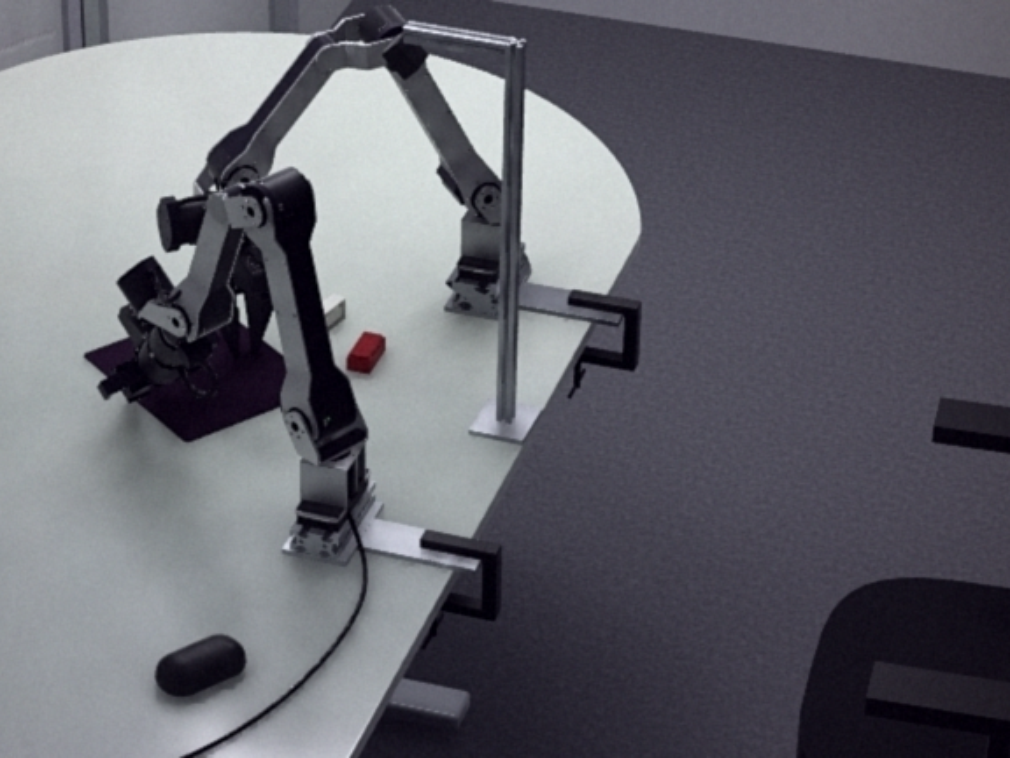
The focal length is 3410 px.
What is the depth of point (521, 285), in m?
4.468
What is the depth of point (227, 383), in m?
4.270
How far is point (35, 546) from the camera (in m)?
3.973
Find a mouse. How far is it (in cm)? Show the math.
Position in the image: (227, 655)
Edges: (157, 684), (243, 647)
Size in the image = √((243 − 157)² + (684 − 647)²) = 94 px
Actual size ≈ 10.5 cm
Distance from the camera = focal length × actual size ÷ size in the image = 3410 × 10.5 ÷ 94 = 380.9 cm
